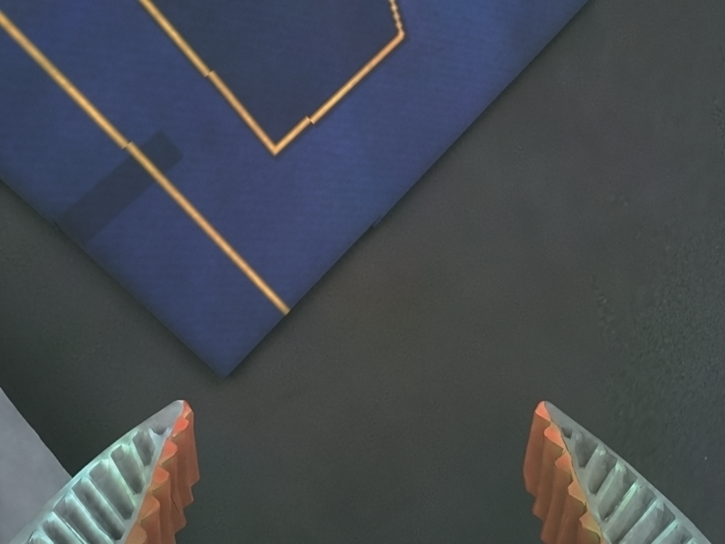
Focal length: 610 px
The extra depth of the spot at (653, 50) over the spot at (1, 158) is 12.0 cm.
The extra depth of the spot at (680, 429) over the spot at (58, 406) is 14.3 cm.
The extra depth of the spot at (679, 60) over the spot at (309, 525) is 6.8 cm.
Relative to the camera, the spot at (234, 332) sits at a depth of 19.7 cm.
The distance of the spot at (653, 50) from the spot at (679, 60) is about 1.9 cm.
